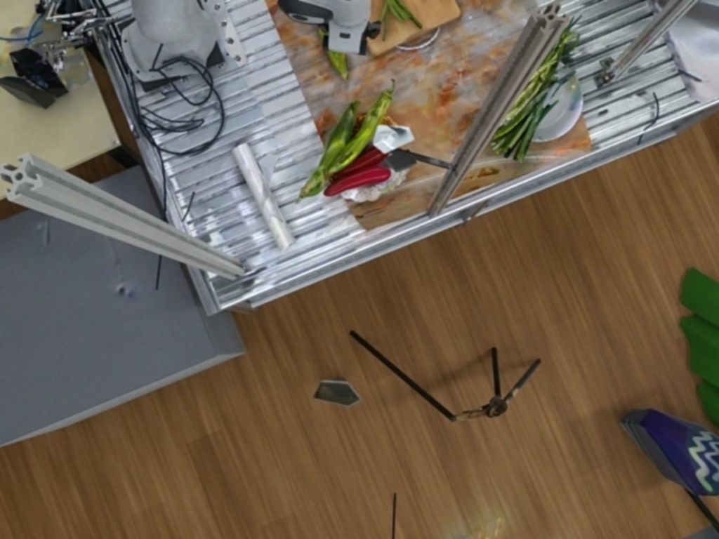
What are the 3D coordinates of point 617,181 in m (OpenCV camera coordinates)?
(0.833, -0.284, 2.879)

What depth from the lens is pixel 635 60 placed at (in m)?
1.996

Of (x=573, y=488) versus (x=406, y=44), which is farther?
(x=573, y=488)

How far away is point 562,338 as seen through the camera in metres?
2.838

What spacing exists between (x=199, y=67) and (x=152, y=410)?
1201mm

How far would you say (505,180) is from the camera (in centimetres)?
213.0

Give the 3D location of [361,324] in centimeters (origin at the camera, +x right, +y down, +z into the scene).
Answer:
(0.8, 17.5, 283.6)

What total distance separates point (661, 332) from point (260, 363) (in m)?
1.277

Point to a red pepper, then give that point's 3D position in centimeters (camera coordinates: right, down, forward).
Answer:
(352, 183), at (-1.7, -19.8, 205.2)

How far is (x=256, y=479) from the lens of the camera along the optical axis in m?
2.796

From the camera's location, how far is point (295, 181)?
2.113 metres

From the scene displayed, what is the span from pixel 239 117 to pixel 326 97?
21.5cm

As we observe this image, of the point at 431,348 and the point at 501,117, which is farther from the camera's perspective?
the point at 431,348

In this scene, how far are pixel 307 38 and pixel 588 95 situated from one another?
2.247 feet

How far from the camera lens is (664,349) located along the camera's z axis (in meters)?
2.838

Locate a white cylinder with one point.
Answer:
(262,197)

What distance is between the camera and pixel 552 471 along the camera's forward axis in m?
2.805

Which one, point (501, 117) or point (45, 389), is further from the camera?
point (45, 389)

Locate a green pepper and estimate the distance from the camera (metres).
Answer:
(367, 129), 2.050 metres

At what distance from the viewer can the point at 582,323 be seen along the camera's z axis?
2842mm
